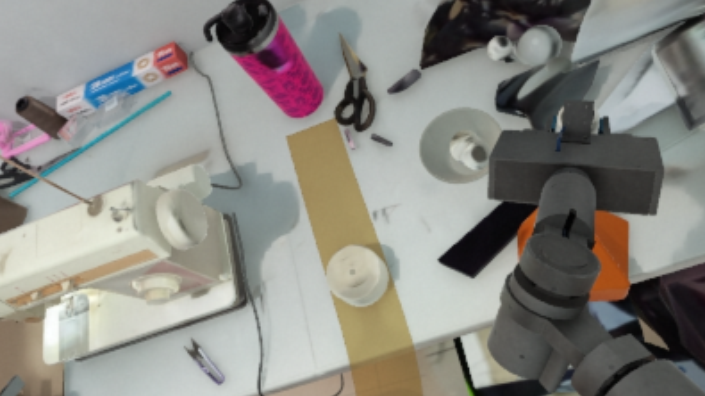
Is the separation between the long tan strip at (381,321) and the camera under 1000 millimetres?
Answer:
yep
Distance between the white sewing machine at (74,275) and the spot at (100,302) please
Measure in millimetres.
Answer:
214
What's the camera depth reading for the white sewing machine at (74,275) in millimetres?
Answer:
753
